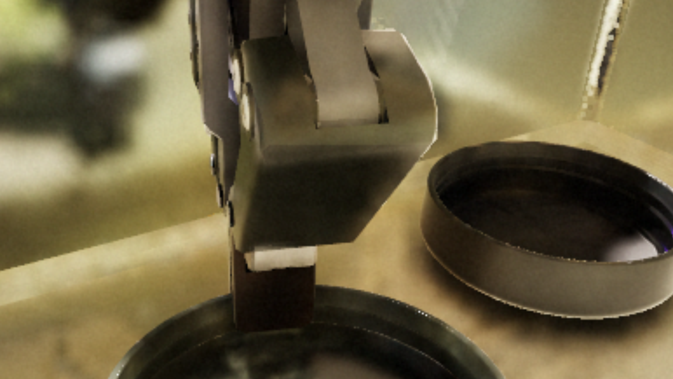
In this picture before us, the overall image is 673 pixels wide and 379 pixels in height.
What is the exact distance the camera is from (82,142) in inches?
9.00

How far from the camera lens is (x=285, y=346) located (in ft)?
0.647

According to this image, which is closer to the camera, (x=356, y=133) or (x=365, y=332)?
(x=356, y=133)

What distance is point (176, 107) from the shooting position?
24.3 centimetres

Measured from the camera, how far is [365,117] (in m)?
0.105

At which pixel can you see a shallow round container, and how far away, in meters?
(560,252), 0.277 meters

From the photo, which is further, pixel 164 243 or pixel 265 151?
pixel 164 243

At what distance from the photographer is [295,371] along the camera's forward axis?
190mm

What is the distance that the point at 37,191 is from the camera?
0.227 m

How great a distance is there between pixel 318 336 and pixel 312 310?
12 millimetres

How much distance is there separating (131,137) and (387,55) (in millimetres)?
149

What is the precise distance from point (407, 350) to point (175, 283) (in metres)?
0.091

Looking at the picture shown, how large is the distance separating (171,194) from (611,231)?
0.566ft

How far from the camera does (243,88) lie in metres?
0.107

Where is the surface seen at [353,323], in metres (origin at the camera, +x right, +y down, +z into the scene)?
(0.004, 0.038, 0.201)

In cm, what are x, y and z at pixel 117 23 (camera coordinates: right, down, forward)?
(-6.9, -5.3, 21.8)

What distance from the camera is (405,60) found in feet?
0.362

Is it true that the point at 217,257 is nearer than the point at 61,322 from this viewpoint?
No
